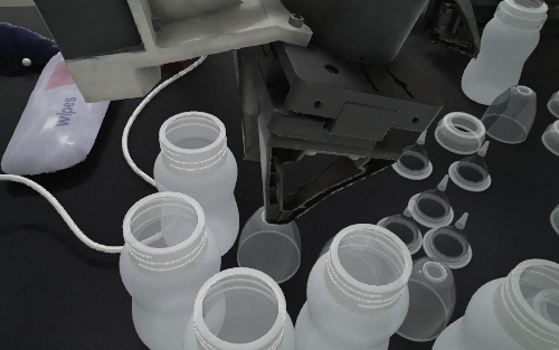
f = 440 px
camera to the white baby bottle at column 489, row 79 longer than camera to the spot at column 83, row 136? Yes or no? yes
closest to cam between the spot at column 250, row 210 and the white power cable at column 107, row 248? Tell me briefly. The white power cable at column 107, row 248, I think.
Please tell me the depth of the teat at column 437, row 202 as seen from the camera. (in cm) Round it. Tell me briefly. Depth: 34 cm.
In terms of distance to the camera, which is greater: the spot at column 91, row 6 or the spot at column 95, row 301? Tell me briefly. The spot at column 95, row 301, it's more distant.
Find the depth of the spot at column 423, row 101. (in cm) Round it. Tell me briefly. 17 cm or so.
